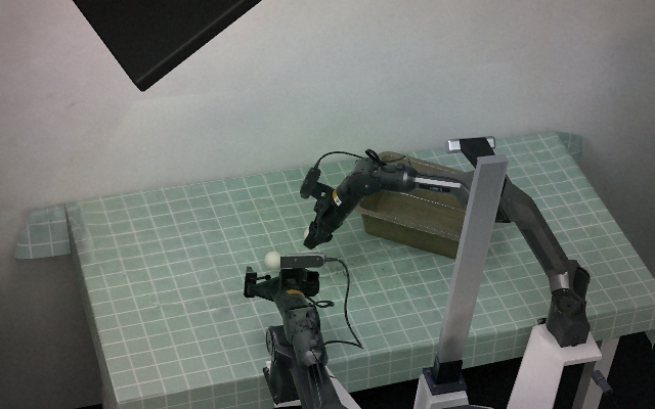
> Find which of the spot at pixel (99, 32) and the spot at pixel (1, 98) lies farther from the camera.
the spot at pixel (1, 98)
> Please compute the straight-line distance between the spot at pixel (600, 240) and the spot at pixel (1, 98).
137 centimetres
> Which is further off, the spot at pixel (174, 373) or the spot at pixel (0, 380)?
the spot at pixel (0, 380)
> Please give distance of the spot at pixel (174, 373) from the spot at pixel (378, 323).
45 centimetres
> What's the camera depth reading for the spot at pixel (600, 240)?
322 centimetres
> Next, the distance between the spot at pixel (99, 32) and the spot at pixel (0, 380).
168 centimetres
